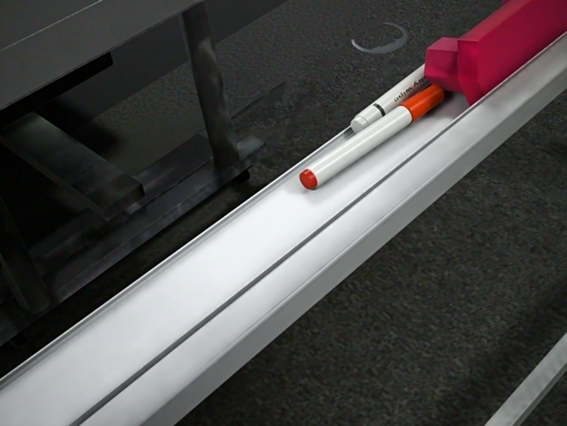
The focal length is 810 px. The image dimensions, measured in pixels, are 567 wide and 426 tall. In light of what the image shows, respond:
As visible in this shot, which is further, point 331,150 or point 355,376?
point 355,376

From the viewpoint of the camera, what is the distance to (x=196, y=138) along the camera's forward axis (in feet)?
5.206

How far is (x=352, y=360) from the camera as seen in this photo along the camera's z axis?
1.254 meters

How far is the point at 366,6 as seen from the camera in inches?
79.67

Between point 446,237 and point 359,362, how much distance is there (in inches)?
12.01

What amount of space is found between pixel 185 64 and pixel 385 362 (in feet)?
3.158

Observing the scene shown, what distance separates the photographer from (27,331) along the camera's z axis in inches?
53.59

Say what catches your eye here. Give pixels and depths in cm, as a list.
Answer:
- white marker [331,168]: 55.4 cm

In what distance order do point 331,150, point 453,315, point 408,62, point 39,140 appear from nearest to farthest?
point 331,150 < point 453,315 < point 39,140 < point 408,62

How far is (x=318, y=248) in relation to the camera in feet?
1.576

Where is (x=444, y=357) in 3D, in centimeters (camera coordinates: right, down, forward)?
(24.7, 22.1, 124.2)

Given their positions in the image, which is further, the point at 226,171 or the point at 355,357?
the point at 226,171

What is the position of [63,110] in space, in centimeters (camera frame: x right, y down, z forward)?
(-49.3, -23.0, 182.2)

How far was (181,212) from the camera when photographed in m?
1.428

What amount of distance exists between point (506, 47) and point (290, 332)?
0.797 meters

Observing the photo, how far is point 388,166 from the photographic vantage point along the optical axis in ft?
1.856

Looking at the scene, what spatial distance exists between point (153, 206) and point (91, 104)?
515 mm

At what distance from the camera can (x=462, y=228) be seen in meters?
1.436
